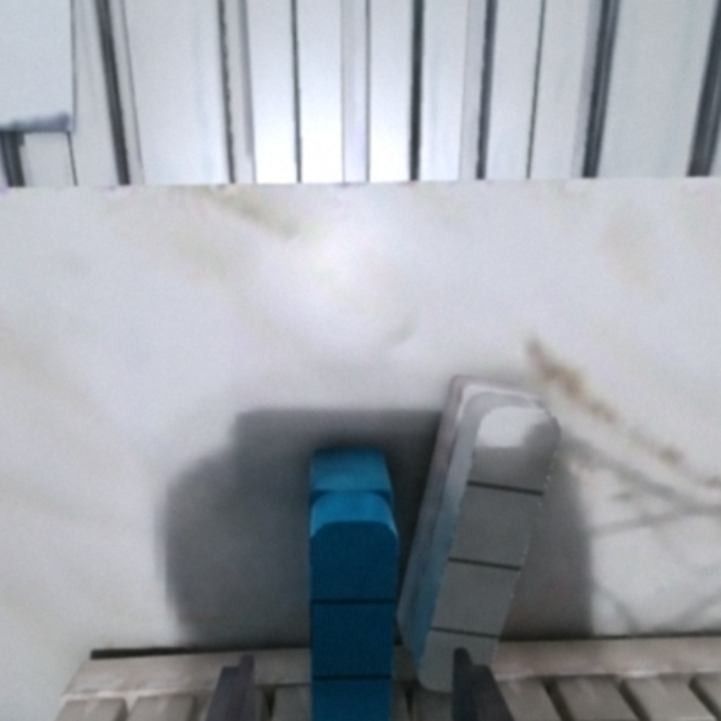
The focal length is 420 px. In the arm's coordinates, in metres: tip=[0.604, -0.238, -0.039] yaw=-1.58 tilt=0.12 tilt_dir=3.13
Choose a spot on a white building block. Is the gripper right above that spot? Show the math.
White building block: at (512, 476)
Going straight down, the gripper lands at: (351, 639)
Offset right in the image ~ 0.059 m
Offset up in the image ~ 0.053 m
Image right, in the arm's axes = (cos(yaw), sin(yaw)) = (cos(-1.58), sin(-1.58)) = (-0.009, -1.000)
Image up, in the arm's axes = (-sin(yaw), cos(yaw)) = (1.000, -0.009)
Move = offset right * image right + offset up * image up = 0.059 * (-0.009, -1.000) + 0.053 * (1.000, -0.009) = (0.052, -0.059) m
Target = tip + move = (0.604, -0.238) + (0.052, -0.059) = (0.656, -0.297) m
Distance to move = sqrt(0.052**2 + (-0.059)**2) = 0.079 m
Lined up (within 0.02 m)? 0.079 >= 0.02, so no
